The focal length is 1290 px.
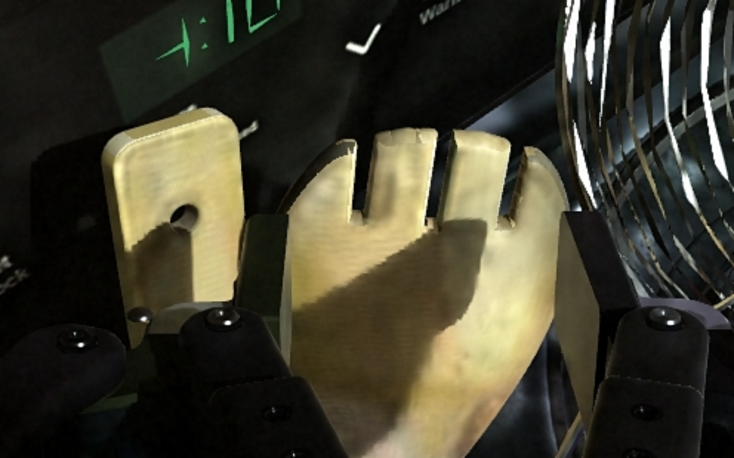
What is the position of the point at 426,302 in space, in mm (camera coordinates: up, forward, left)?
(-14, 248, -12)

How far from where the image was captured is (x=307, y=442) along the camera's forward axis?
0.138m

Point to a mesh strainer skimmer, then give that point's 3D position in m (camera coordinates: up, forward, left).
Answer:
[567, 12], at (0.045, 0.264, -0.041)

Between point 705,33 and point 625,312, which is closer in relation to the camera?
point 625,312

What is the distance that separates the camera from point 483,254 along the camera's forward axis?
9.59 inches

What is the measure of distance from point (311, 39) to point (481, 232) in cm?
8.2

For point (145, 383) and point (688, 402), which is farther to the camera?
point (145, 383)

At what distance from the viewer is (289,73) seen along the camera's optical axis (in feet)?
0.990

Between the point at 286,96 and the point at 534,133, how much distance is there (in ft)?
0.707

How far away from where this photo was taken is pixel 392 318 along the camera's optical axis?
25.1 centimetres

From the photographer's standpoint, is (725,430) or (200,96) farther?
(200,96)

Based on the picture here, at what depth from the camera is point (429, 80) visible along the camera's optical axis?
1.122 feet

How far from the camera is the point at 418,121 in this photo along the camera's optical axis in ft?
1.138

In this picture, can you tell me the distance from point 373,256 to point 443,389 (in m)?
0.041

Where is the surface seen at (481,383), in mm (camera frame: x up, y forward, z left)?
(-32, 269, -24)

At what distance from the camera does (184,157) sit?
0.238 metres

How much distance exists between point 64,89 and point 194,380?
4.56 inches

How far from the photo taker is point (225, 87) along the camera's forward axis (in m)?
0.290
